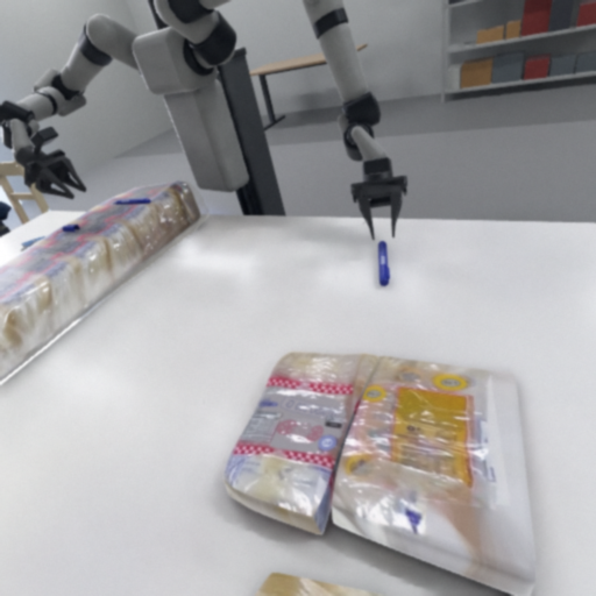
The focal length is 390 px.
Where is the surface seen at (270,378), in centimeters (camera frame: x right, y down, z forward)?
(-3.6, 10.7, 51.2)

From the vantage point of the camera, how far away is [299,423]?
447mm

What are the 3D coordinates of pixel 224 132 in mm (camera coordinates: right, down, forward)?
(-201, -451, 1050)

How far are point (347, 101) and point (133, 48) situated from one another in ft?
2.005

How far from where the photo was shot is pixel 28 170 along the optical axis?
862 mm

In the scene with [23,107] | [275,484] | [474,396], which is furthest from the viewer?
[23,107]

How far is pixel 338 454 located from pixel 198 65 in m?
0.919

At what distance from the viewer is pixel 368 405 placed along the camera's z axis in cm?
44.6

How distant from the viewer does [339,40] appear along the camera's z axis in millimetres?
693

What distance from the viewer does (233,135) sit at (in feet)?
3.530

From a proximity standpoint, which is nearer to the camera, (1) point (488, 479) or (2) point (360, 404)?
(1) point (488, 479)

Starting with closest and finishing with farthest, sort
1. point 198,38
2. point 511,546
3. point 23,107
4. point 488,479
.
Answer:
point 511,546 → point 488,479 → point 198,38 → point 23,107

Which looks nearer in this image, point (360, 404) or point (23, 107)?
point (360, 404)

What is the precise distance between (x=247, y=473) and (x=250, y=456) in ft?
0.067

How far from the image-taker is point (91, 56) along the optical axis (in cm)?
100.8

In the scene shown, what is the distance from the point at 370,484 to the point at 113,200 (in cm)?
96.0

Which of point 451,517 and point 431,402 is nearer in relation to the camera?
point 451,517

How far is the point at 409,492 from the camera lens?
0.347m

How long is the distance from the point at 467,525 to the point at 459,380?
17.9 cm

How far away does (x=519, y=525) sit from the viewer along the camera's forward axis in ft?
1.022

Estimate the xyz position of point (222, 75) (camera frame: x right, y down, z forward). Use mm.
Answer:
(-204, -606, 1049)

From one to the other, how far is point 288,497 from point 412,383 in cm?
19.9

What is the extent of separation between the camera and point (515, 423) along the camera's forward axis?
1.304 ft
